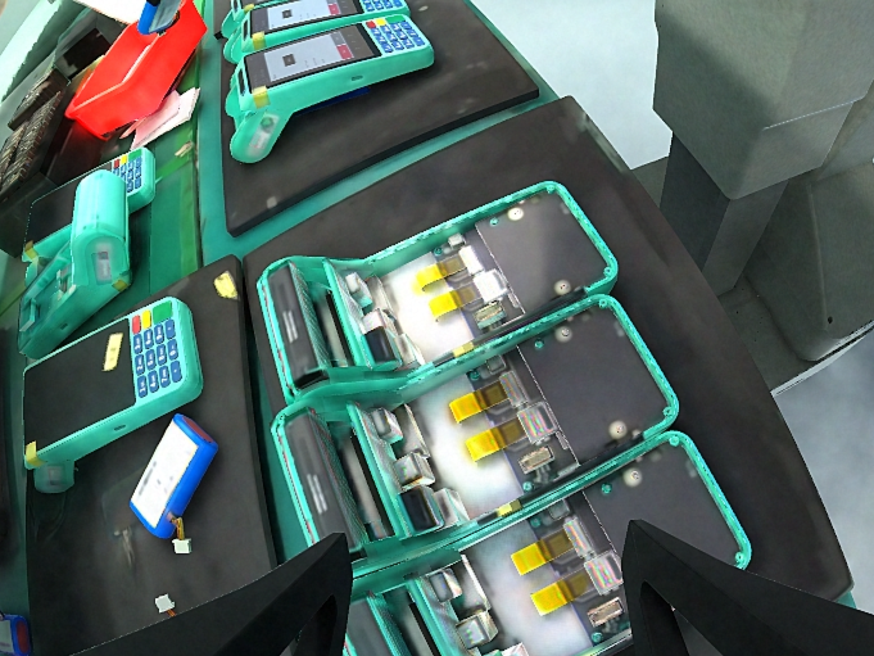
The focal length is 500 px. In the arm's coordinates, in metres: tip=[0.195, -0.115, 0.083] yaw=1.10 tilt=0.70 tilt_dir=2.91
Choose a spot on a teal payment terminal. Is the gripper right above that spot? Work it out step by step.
Teal payment terminal: at (478, 280)
Going straight down, the gripper lands at: (533, 542)
Offset right in the picture ~ -0.026 m
Offset up in the picture ~ 0.133 m
Picture right, in the arm's axes = (cos(yaw), sin(yaw)) = (cos(1.10), sin(1.10)) = (0.454, 0.891)
Picture up, in the arm's axes = (-sin(yaw), cos(yaw)) = (-0.891, 0.454)
Move = offset right * picture right + offset up * picture up = -0.026 * (0.454, 0.891) + 0.133 * (-0.891, 0.454) = (-0.130, 0.037) m
New position = tip + move = (0.195, -0.115) + (-0.130, 0.037) = (0.065, -0.078) m
Length of the move = sqrt((-0.130)**2 + 0.037**2) = 0.135 m
Lined up (within 0.02 m)? 0.135 >= 0.02, so no
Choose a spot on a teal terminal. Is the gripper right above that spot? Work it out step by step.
Teal terminal: at (262, 120)
Going straight down, the gripper lands at: (533, 542)
Offset right in the picture ~ -0.184 m
Offset up in the picture ~ 0.279 m
Picture right, in the arm's axes = (cos(yaw), sin(yaw)) = (cos(1.10), sin(1.10)) = (0.454, 0.891)
Picture up, in the arm's axes = (-sin(yaw), cos(yaw)) = (-0.891, 0.454)
Move = offset right * picture right + offset up * picture up = -0.184 * (0.454, 0.891) + 0.279 * (-0.891, 0.454) = (-0.332, -0.037) m
New position = tip + move = (0.195, -0.115) + (-0.332, -0.037) = (-0.137, -0.152) m
Length of the move = sqrt((-0.332)**2 + (-0.037)**2) = 0.334 m
Lined up (within 0.02 m)? 0.334 >= 0.02, so no
